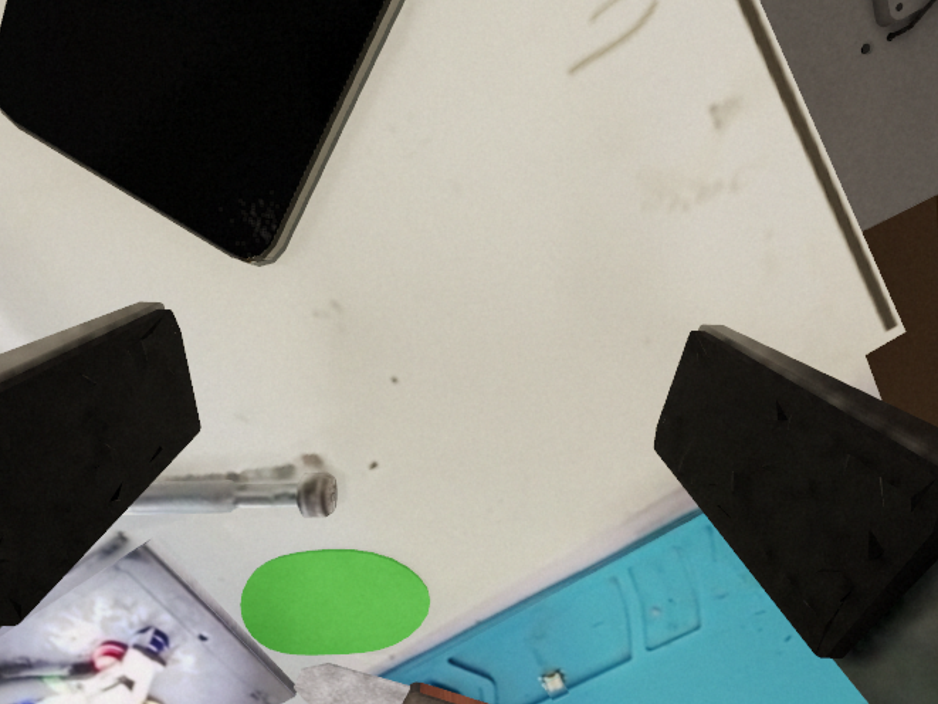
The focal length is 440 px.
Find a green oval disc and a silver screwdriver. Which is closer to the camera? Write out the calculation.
Green oval disc: at (317, 594), depth ≈ 16.7 cm
Silver screwdriver: at (315, 496), depth ≈ 14.2 cm
Compare the depths: 14.2 < 16.7
Closer: silver screwdriver
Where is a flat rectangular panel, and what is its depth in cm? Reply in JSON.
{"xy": [51, 690], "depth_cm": 18.0}
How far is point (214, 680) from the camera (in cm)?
17.8
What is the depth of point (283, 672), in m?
0.181
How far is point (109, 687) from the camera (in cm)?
17.9
